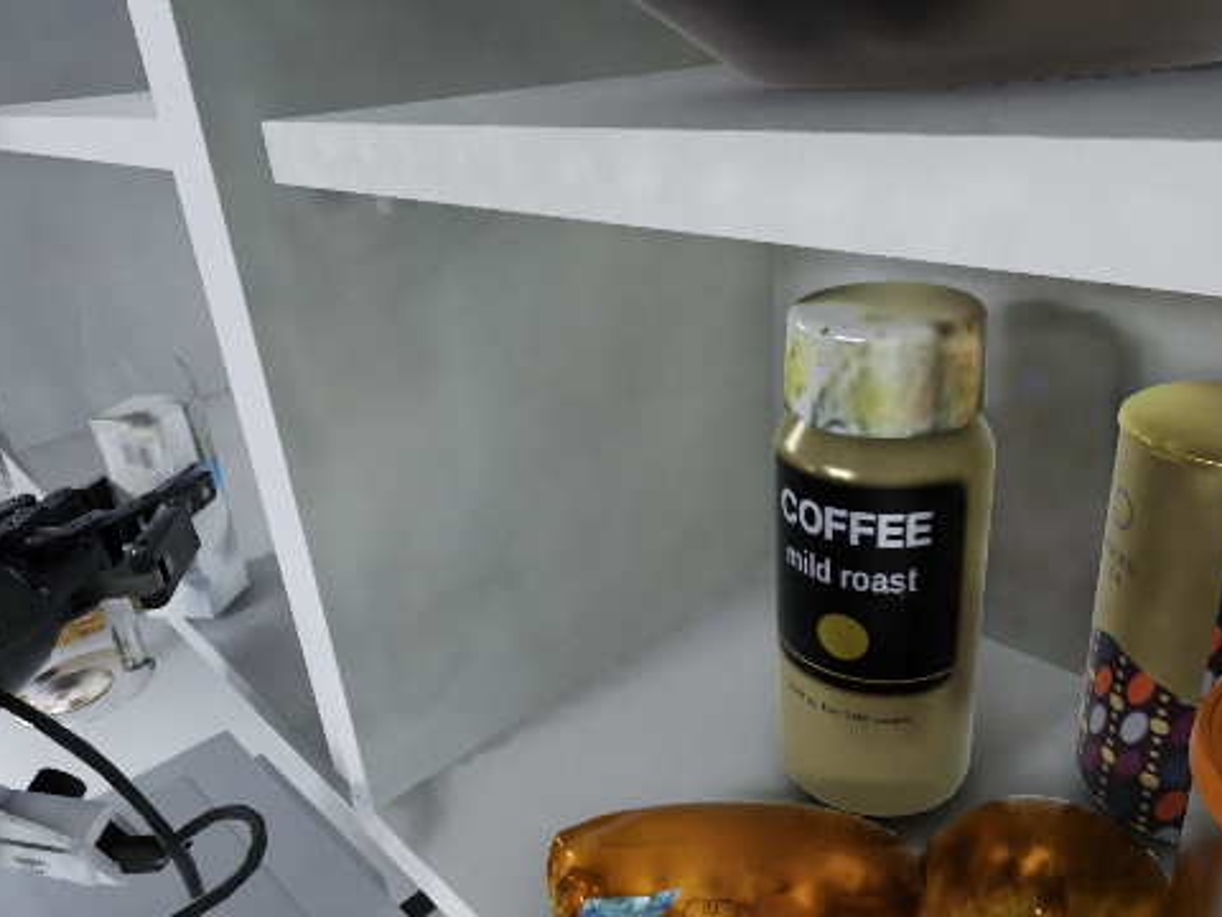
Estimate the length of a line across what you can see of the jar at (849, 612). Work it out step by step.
Real span: about 7.2 cm
Edges: (776, 611), (982, 616)
Span in the image = sqrt((982 - 776)^2 + (616 - 611)^2) = 206 px
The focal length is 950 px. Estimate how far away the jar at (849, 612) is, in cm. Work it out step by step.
Depth = focal length * real span / span in the image = 950 * 7.2 / 206 = 33.2 cm
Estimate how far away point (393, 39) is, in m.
0.307
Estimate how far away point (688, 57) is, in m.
0.398
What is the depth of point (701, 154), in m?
0.165
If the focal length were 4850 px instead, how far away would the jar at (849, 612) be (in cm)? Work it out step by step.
Depth = focal length * real span / span in the image = 4850 * 7.2 / 206 = 169.5 cm
